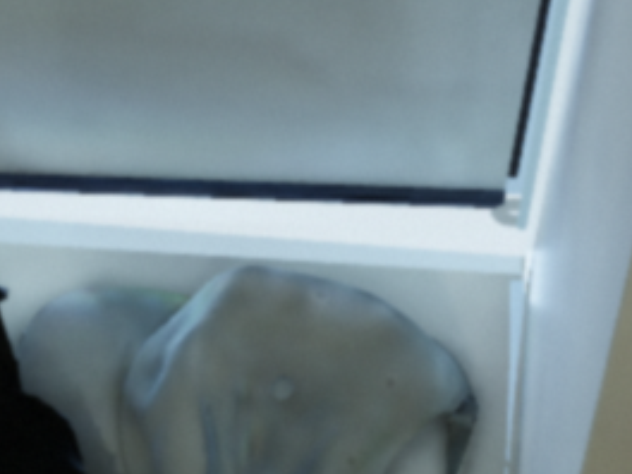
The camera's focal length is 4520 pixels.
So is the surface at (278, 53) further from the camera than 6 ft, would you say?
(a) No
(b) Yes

(b)

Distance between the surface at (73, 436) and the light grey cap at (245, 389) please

0.4 ft.

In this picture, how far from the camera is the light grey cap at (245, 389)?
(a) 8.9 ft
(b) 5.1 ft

(a)

